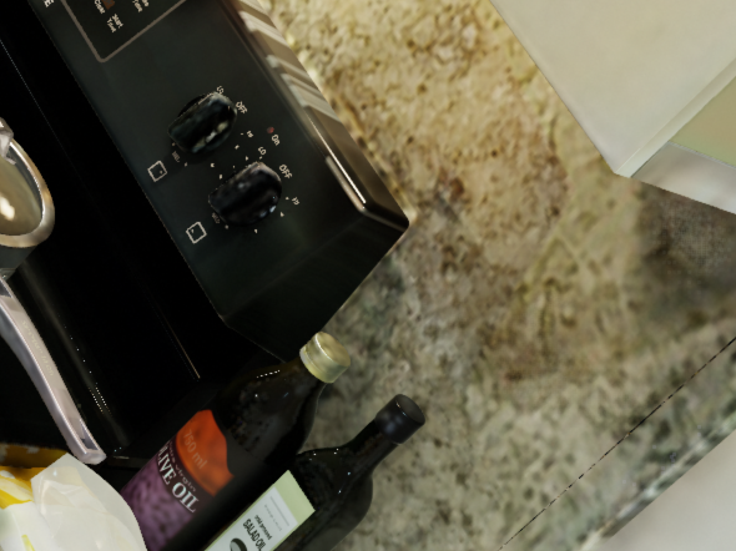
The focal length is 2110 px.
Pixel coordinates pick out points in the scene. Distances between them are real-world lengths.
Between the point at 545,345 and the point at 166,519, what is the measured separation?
0.32 metres

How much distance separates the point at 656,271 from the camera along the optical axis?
5.001 ft

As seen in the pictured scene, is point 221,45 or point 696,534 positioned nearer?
point 696,534

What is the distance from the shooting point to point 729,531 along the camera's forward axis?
148.3 centimetres

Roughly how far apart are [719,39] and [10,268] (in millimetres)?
604

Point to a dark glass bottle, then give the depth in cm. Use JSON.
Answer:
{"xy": [276, 510], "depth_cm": 159.3}

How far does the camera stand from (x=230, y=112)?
5.395 ft

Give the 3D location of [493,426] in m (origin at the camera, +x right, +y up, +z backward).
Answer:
(0.093, -0.112, -1.586)

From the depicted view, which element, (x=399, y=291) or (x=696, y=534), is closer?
(x=696, y=534)

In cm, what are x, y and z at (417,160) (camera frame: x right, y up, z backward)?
(3.8, 9.0, -165.7)

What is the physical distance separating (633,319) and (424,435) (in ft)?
0.64

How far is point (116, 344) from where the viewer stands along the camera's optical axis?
1.70 meters

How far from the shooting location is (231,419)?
159.6cm

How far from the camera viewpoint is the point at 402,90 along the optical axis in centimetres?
167.4

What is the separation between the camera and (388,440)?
1570mm

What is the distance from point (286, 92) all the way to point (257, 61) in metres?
0.04

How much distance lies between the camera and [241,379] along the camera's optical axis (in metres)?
1.61
